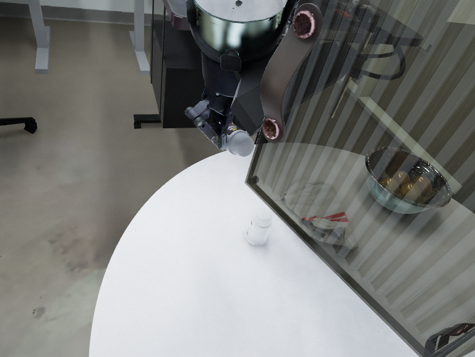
What gripper opening do I need for the white shaker at (257, 230), in inches?
1.4

between the pepper shaker at (237, 141) and the white shaker at (257, 230) which is further from camera
white shaker

How much is the distance from the pepper shaker at (237, 141) to the white shaker at (257, 230), in inches?
8.2

